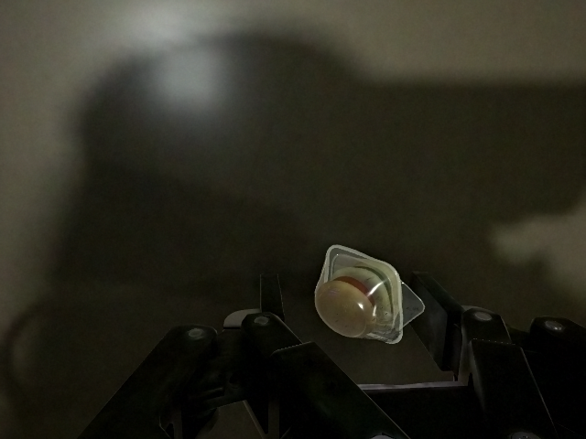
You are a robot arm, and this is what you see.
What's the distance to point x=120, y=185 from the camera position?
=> 16 centimetres
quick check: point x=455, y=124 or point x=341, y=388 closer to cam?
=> Point x=341, y=388
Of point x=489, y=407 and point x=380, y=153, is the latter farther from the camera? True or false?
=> True
